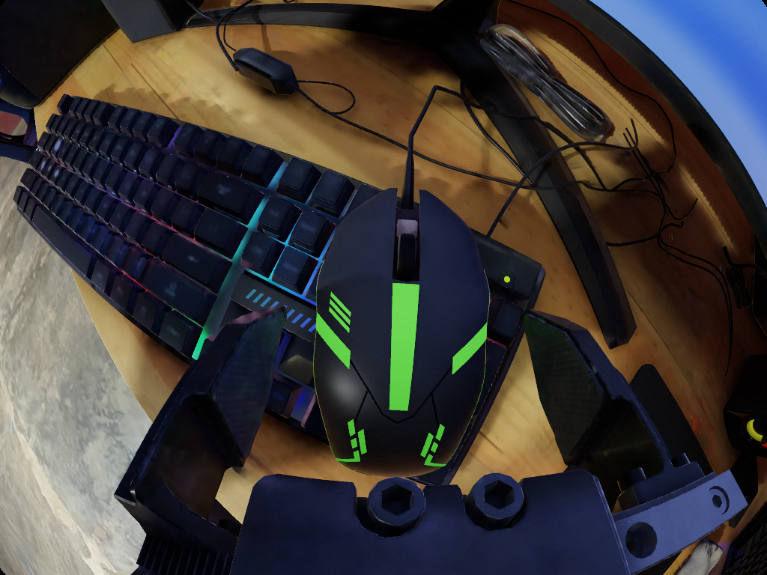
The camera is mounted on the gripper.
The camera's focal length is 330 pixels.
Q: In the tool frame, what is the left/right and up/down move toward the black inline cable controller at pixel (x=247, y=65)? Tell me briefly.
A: 10.5 cm left and 10.9 cm up, roughly.
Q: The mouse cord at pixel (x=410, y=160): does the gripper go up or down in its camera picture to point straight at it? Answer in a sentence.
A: The answer is up.
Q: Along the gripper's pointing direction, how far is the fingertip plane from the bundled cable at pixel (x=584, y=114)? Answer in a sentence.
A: I'd say 12.3 cm.
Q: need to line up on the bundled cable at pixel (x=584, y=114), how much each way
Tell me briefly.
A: About 12.9 cm right and 7.9 cm up.
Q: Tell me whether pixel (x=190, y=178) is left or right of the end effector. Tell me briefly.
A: Pixel (x=190, y=178)? left.
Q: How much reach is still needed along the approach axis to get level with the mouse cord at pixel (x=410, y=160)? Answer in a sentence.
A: The mouse cord at pixel (x=410, y=160) is 5.5 cm ahead.
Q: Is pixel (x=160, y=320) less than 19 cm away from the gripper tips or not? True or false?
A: True.
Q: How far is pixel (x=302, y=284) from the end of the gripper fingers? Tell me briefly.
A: 6.2 cm, roughly.
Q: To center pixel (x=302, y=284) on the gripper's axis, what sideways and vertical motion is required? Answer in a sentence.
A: In the gripper's own frame, pointing the fingers straight at pixel (x=302, y=284) calls for a shift of 4.6 cm left and 1.1 cm down.
